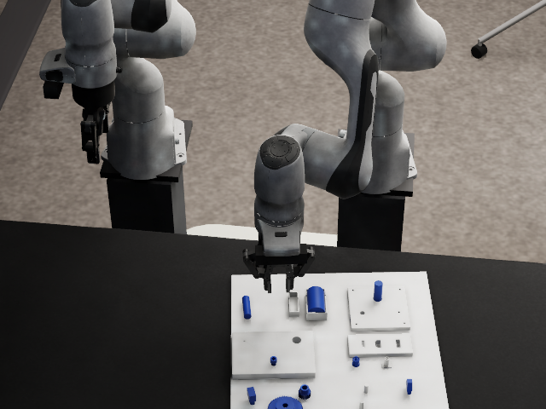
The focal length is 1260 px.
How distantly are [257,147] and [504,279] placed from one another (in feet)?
5.705

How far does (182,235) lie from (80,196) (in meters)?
1.412

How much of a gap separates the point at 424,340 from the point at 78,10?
0.871 m

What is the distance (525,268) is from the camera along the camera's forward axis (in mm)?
2501

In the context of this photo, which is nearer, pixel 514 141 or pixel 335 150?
pixel 335 150

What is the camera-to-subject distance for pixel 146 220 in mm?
2780

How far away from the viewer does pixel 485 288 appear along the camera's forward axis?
8.068 feet

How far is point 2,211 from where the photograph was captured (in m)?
3.873

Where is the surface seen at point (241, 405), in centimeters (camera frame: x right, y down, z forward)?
(-5.5, 35.4, 223.0)

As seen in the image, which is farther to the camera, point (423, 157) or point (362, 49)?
point (423, 157)

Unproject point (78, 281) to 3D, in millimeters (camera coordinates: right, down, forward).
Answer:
(-380, 151, 2479)

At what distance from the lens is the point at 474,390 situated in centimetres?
226.1

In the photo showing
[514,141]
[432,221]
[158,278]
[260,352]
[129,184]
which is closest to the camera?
[260,352]

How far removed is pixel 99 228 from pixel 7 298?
256 millimetres

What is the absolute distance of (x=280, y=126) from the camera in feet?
13.766

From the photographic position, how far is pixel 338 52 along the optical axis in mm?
2136

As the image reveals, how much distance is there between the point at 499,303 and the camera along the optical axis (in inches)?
95.55
